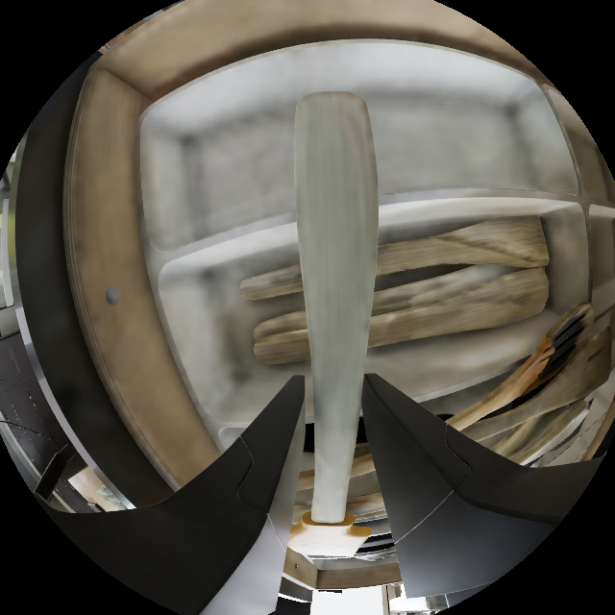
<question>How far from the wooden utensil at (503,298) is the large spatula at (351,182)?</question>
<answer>14.1 cm.</answer>
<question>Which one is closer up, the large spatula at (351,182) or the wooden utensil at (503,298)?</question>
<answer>The large spatula.</answer>
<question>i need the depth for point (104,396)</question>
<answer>6.5 cm.</answer>
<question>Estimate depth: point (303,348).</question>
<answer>13.3 cm.</answer>
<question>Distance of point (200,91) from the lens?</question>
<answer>7.6 cm.</answer>
